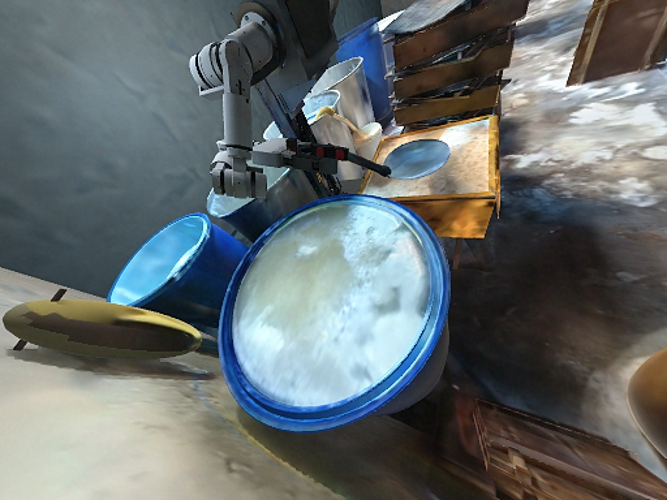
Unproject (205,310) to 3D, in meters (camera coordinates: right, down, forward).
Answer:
(-0.633, 0.299, 0.962)

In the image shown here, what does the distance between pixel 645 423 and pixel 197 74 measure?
1.77m

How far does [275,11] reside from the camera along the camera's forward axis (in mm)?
591

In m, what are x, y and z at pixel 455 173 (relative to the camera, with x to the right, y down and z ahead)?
(0.512, -0.320, 0.820)

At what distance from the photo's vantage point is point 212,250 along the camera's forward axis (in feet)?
3.11

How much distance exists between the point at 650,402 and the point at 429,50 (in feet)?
5.46

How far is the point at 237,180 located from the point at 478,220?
87.9cm

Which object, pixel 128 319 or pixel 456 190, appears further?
pixel 456 190

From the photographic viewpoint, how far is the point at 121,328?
0.43 meters

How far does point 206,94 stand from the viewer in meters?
0.57

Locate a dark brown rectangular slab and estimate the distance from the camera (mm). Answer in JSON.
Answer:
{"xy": [566, 453], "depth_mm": 579}

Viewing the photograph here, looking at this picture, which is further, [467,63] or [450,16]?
[467,63]

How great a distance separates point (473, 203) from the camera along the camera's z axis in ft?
2.40

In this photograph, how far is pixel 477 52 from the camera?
3.018ft

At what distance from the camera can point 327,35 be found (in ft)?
2.53

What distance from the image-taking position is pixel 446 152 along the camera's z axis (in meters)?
0.85

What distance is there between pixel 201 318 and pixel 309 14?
4.425 ft

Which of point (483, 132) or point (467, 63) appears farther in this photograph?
point (467, 63)
